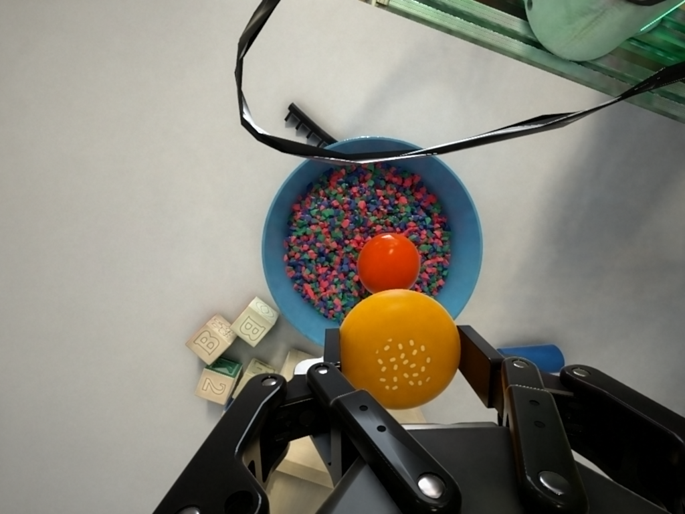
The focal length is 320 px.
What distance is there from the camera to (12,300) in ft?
1.007

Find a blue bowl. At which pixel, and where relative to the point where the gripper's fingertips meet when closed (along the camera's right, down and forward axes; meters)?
[469, 237], offset (0.077, -0.061, 0.093)

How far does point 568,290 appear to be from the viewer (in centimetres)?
33.2

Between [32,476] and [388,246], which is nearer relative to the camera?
[388,246]

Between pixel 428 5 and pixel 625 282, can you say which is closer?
pixel 625 282

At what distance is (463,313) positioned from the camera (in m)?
0.330

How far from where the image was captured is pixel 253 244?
31.0 cm

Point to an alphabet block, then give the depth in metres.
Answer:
[260,322], 0.290 metres

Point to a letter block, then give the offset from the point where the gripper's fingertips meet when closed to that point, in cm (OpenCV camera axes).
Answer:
(222, 338), offset (-13.9, 3.0, 12.4)

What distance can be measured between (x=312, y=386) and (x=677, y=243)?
428mm

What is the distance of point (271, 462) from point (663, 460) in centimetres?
11.8

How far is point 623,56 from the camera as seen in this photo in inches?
16.59

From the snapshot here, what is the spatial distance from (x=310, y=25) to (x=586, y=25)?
294mm

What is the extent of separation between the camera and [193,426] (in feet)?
1.097

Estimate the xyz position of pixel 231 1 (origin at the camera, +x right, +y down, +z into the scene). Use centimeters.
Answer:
(-9.8, -22.6, 27.8)

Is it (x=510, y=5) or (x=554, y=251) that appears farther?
(x=510, y=5)

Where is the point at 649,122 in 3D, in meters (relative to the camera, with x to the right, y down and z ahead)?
(0.303, -0.133, 0.310)

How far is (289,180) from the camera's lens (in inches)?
9.36

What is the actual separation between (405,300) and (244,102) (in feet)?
0.448

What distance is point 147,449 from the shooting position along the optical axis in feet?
1.102

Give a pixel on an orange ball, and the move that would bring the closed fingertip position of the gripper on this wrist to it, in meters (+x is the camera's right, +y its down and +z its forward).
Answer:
(380, 257), offset (0.000, -0.044, 0.063)
